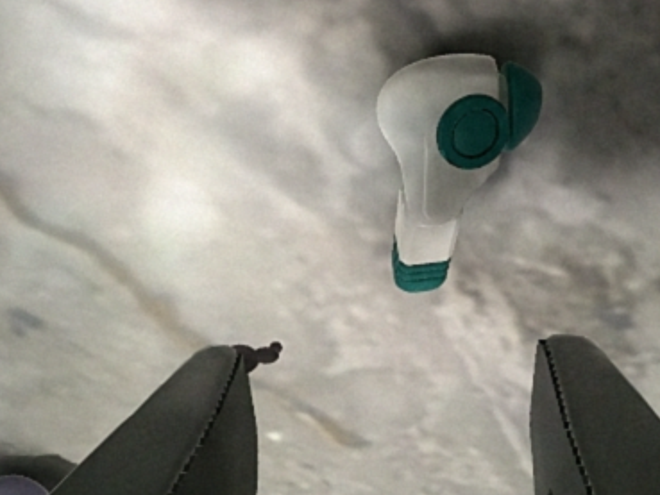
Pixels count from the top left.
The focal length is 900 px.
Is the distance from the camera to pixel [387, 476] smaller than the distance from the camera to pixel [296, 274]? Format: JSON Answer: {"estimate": false}
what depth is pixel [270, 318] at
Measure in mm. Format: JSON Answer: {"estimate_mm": 116}
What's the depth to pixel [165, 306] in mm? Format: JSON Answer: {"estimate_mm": 117}
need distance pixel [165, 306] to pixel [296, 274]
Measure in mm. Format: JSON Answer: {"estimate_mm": 18}
